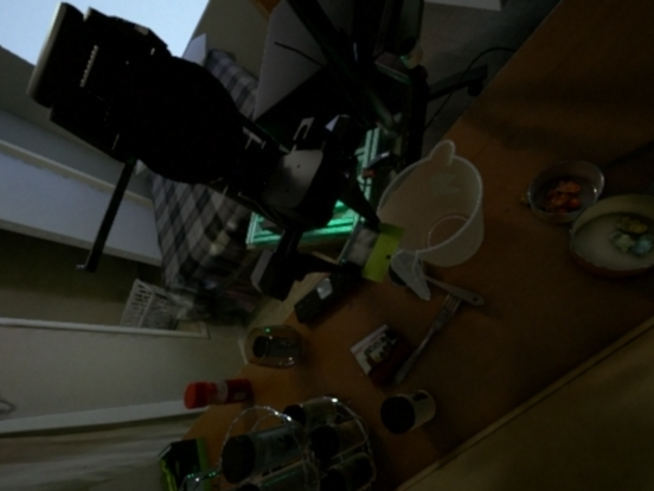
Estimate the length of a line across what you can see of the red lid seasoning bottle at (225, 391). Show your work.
True span ≈ 9.6 cm
Edge pixels: (209, 393), (252, 390)
Apparent span = √((252 - 209)² + (393 - 390)²) = 43 px
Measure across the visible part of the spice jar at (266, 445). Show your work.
True span ≈ 4.4 cm
Edge pixels: (261, 429), (274, 468)
Apparent span = √((274 - 261)² + (468 - 429)²) = 41 px
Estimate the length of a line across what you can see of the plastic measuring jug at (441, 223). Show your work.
True span ≈ 15.7 cm
Edge pixels: (395, 177), (472, 255)
Apparent span = √((472 - 395)² + (255 - 177)²) = 110 px
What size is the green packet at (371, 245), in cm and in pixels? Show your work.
True span ≈ 6.3 cm
Edge pixels: (358, 274), (381, 223)
Apparent span = √((381 - 358)² + (274 - 223)²) = 56 px
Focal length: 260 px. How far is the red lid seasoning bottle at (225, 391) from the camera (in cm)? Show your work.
Depth = focal length · true span / apparent span = 260 · 9.6 / 43 = 58.0 cm
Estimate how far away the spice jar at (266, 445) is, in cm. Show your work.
Depth = focal length · true span / apparent span = 260 · 4.4 / 41 = 27.9 cm
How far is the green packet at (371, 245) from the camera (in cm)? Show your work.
Depth = focal length · true span / apparent span = 260 · 6.3 / 56 = 29.2 cm
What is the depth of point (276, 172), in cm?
21.4
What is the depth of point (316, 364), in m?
0.53
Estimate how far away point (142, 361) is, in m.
1.49
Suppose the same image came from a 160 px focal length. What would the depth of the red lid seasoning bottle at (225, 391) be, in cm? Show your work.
Depth = focal length · true span / apparent span = 160 · 9.6 / 43 = 35.7 cm
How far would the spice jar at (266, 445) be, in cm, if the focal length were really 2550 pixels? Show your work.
Depth = focal length · true span / apparent span = 2550 · 4.4 / 41 = 273.7 cm
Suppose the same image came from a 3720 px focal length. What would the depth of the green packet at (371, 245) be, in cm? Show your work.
Depth = focal length · true span / apparent span = 3720 · 6.3 / 56 = 418.5 cm
